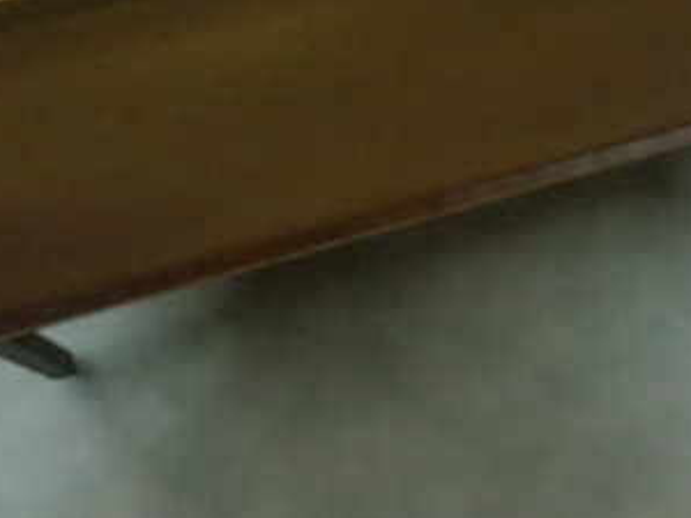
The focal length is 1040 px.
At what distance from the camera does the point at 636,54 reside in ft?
3.128

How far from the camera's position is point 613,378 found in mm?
2056

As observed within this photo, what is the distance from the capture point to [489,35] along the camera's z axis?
2.597ft

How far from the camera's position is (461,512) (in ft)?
6.560

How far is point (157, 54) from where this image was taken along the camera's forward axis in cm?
65.8

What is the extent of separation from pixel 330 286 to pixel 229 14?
1.474m

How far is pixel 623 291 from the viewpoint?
6.870 ft

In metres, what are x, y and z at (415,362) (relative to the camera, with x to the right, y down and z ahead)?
(0.139, 0.200, 2.059)

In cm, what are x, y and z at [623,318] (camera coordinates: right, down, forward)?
(55.8, 12.1, 208.2)

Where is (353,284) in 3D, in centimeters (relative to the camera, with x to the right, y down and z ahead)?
(1.7, 4.9, 209.0)

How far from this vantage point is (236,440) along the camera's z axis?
6.639ft

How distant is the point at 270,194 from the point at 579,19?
400mm

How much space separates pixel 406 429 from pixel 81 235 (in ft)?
3.667

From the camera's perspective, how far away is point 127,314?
2.073 m

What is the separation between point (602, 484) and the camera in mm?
2013
